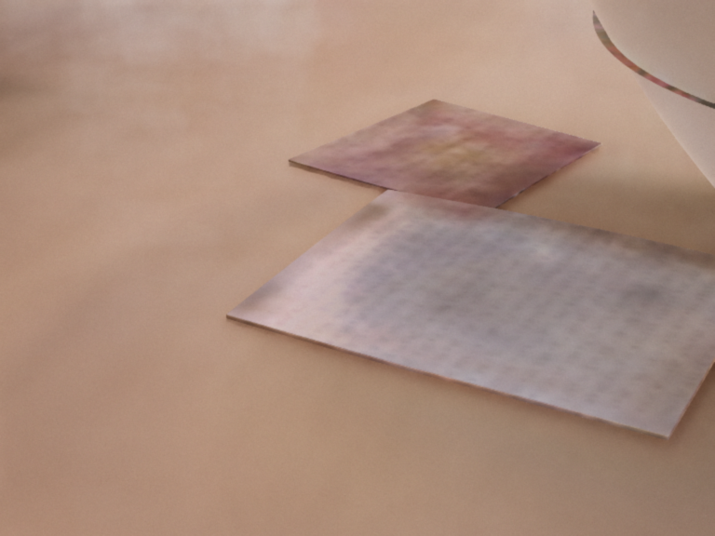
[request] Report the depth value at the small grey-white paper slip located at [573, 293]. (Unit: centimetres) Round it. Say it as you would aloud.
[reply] Thirty-two centimetres
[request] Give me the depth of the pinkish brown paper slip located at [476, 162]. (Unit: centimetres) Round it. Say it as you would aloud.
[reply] Forty centimetres
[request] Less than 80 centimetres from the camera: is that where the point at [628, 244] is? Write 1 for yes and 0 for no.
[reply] 1
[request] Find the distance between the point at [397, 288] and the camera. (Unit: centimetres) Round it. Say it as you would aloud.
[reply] Thirty-three centimetres
